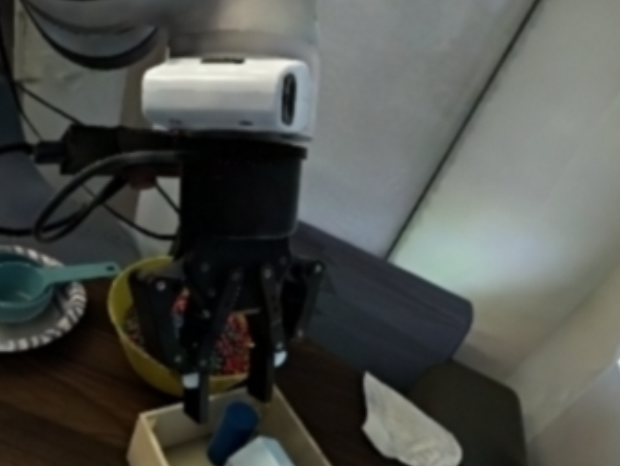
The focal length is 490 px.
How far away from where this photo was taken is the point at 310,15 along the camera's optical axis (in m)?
0.280

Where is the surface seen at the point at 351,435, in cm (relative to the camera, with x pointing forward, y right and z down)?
(50.0, 4.0, 21.4)

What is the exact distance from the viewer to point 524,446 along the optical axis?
1317 millimetres

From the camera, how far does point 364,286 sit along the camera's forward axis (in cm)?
149.2

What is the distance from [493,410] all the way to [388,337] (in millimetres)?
338

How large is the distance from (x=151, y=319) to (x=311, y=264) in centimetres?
12.2

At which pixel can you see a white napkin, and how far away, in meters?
(388, 410), 0.548 meters

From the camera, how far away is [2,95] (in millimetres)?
1625

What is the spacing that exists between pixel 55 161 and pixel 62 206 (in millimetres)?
1584

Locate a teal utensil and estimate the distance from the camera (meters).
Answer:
[26, 290], 0.464 meters

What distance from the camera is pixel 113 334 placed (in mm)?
483

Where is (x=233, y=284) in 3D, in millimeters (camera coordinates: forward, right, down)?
(292, -48, 33)

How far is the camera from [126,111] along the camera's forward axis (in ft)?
5.970

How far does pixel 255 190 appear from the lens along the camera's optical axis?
0.274 meters

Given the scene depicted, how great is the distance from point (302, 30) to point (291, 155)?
62 millimetres

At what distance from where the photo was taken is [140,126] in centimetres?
182.8
